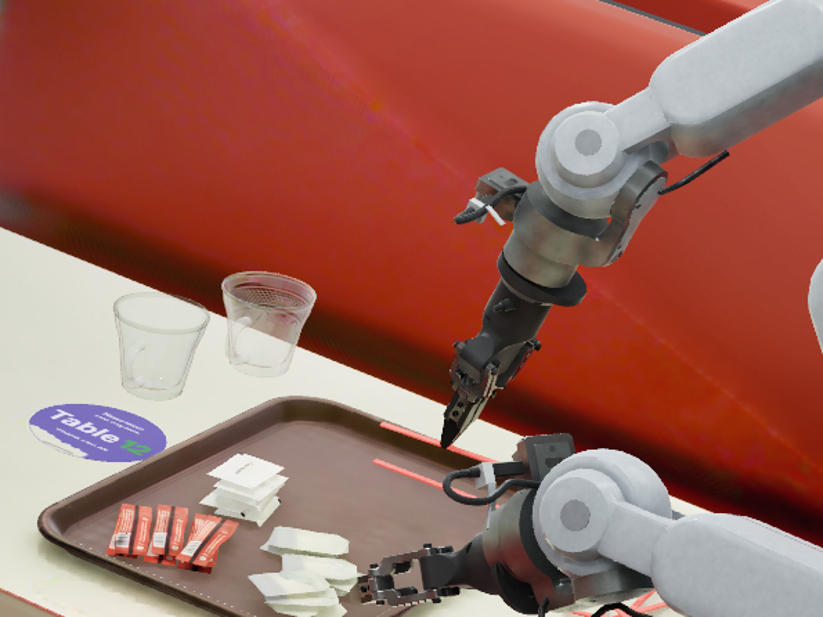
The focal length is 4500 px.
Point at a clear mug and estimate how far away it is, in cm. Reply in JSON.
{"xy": [163, 323], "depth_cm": 400.0}
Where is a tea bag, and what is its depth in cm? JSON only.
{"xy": [299, 536], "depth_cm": 371.3}
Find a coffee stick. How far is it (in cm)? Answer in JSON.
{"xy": [169, 542], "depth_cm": 367.6}
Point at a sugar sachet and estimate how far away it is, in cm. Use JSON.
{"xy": [237, 472], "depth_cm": 376.3}
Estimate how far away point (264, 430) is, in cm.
392.9
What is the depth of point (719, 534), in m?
3.057
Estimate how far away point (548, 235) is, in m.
3.701
